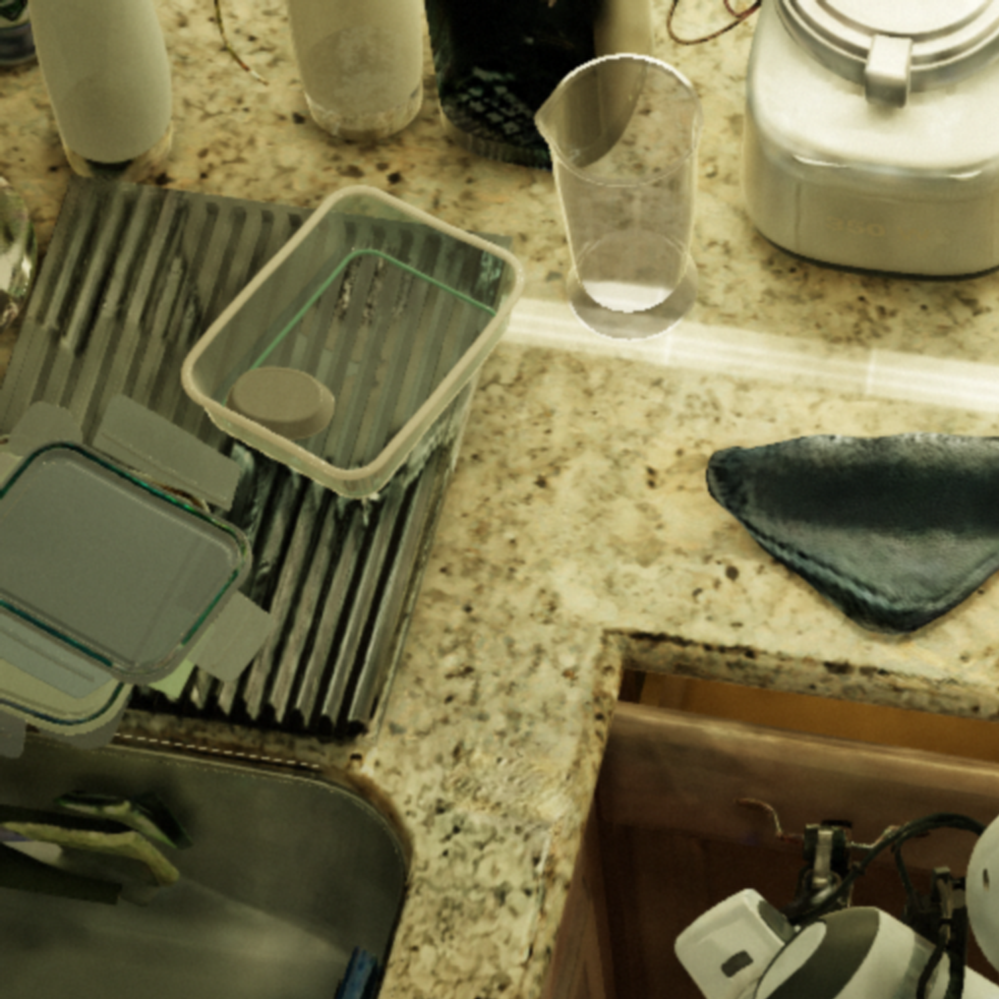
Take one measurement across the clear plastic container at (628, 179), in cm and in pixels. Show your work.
Physical span ≈ 9.0 cm
Edges: (558, 198), (695, 198)
Span in the image = 695 − 558 = 137 px
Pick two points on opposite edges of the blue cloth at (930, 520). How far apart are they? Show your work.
Physical span ≈ 12.8 cm
Edges: (930, 432), (930, 623)
Span in the image = 623 − 432 = 191 px
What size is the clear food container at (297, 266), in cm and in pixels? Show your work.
Physical span ≈ 20.2 cm
Edges: (261, 450), (445, 222)
Span in the image = √((445 − 261)² + (450 − 222)²) = 293 px
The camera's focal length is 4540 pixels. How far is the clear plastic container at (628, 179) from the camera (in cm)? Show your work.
Depth = focal length × physical span / span in the image = 4540 × 9.0 / 137 = 298.2 cm
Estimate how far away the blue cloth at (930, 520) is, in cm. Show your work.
Depth = focal length × physical span / span in the image = 4540 × 12.8 / 191 = 304.3 cm
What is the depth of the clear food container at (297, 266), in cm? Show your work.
Depth = focal length × physical span / span in the image = 4540 × 20.2 / 293 = 313.0 cm
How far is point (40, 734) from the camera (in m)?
2.915
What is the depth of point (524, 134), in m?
3.111
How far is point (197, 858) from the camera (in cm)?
300.3
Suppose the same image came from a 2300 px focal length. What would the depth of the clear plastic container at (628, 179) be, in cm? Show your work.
Depth = focal length × physical span / span in the image = 2300 × 9.0 / 137 = 151.1 cm
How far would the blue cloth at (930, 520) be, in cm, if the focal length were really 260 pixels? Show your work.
Depth = focal length × physical span / span in the image = 260 × 12.8 / 191 = 17.4 cm
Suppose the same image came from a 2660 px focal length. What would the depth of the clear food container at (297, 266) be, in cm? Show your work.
Depth = focal length × physical span / span in the image = 2660 × 20.2 / 293 = 183.4 cm
